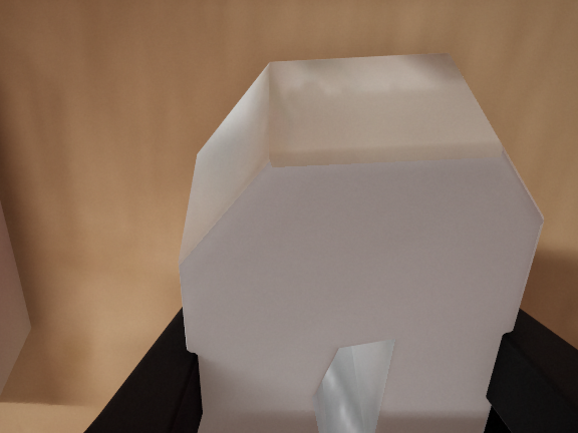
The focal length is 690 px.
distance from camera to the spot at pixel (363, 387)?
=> 91 mm.
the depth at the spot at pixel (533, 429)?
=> 66 mm.
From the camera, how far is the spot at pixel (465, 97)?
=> 70 mm.
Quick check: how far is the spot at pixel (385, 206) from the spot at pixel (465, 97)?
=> 15 mm.
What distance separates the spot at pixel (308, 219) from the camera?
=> 64 mm.
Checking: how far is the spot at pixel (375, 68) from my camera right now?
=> 77 mm.
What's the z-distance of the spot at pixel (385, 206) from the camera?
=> 64 mm.
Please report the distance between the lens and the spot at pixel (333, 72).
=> 77 mm.
